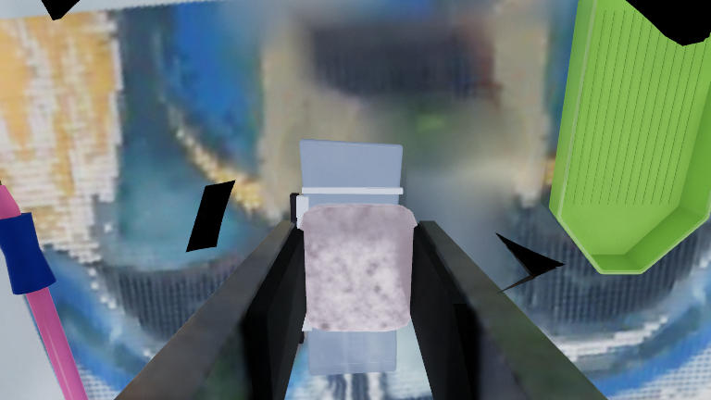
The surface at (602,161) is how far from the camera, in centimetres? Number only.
11.1
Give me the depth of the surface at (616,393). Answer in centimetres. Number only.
13.7
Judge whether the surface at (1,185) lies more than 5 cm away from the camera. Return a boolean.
true
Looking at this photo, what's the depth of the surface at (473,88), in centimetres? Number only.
10.8
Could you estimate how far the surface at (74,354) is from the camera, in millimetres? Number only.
134
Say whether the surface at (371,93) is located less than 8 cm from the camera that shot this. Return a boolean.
false
